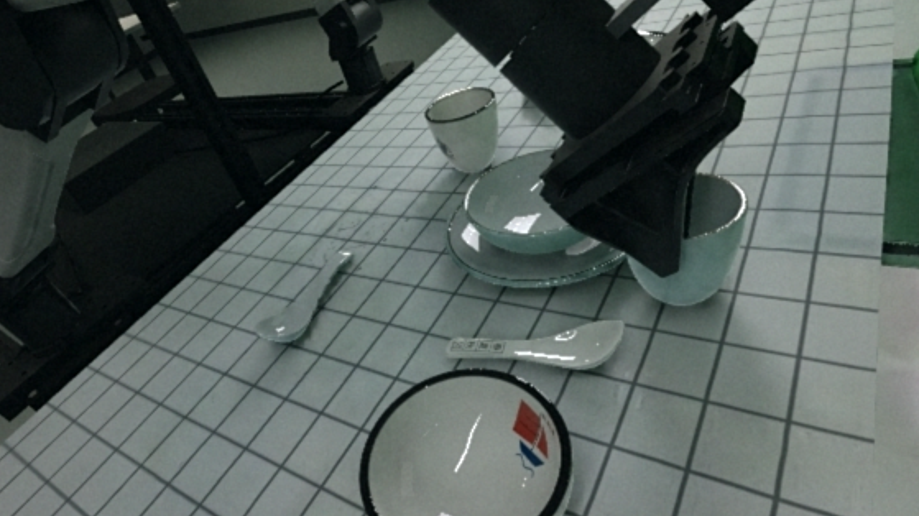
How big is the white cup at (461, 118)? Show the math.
True size ≈ 9.0 cm
Edge pixels: (461, 90), (461, 170)
Size in the image = 170 − 90 = 80 px
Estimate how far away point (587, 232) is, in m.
0.307
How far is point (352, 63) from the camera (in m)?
0.872
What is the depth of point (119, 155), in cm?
106.0
